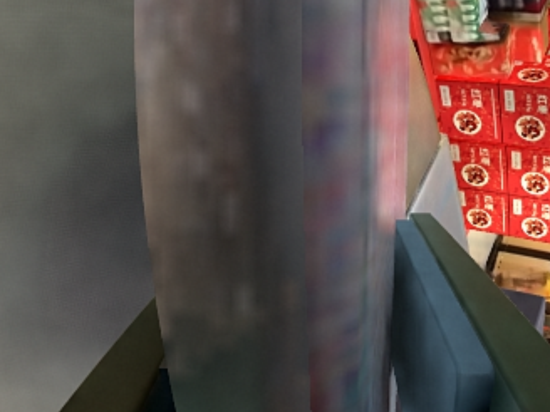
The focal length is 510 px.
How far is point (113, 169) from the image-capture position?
18.8cm

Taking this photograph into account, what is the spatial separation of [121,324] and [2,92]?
0.10 meters

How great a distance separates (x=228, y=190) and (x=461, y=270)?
1.62 inches

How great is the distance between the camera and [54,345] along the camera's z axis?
17.1 cm

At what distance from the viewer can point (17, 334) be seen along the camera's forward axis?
0.16m

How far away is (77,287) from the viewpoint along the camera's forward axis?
7.04 inches

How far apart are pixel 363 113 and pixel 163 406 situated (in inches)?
1.10

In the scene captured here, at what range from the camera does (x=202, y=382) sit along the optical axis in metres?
0.02

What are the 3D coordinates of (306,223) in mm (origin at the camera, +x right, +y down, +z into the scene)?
(1, 1, 20)

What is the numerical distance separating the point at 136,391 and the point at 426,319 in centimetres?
2.9

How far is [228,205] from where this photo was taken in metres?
0.02

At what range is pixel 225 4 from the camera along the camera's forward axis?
0.058 ft

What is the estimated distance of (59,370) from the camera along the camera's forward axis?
173mm

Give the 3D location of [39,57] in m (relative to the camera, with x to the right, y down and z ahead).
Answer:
(-0.081, -0.052, 0.157)

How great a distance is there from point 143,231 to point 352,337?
0.19m

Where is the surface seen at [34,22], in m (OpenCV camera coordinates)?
(-0.082, -0.064, 0.153)

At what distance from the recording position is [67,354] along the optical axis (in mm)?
176
